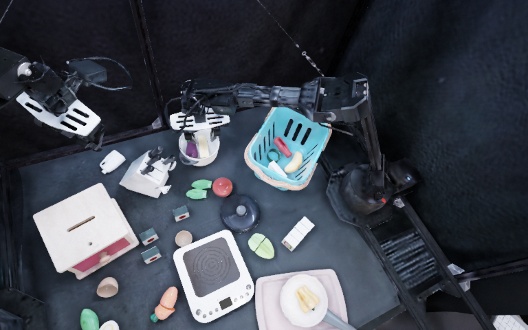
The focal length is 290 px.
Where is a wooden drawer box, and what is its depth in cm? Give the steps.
Position in the image: (83, 228)
Opposite edges: (68, 198), (102, 265)
Apparent size = sqrt((102 - 68)^2 + (265 - 198)^2) = 75 px
Real size ≈ 18.0 cm
Depth = focal length * real size / apparent size = 290 * 18.0 / 75 = 69.6 cm
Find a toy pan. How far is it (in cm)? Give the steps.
Position in the image: (291, 314)
Opposite edges: (295, 325), (327, 300)
Apparent size = sqrt((327 - 295)^2 + (325 - 300)^2) = 41 px
Real size ≈ 9.7 cm
Depth = focal length * real size / apparent size = 290 * 9.7 / 41 = 68.6 cm
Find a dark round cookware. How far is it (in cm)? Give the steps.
Position in the image: (238, 217)
Opposite edges: (220, 213), (260, 213)
Apparent size = 260 - 220 = 40 px
Real size ≈ 11.3 cm
Depth = focal length * real size / apparent size = 290 * 11.3 / 40 = 81.9 cm
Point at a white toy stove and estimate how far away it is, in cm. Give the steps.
Position in the image: (210, 296)
Opposite edges: (198, 240), (228, 312)
Apparent size = sqrt((228 - 198)^2 + (312 - 240)^2) = 78 px
Real size ≈ 18.1 cm
Depth = focal length * real size / apparent size = 290 * 18.1 / 78 = 67.3 cm
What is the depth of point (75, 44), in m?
0.60
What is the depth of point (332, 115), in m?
0.56
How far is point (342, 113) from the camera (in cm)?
54.7
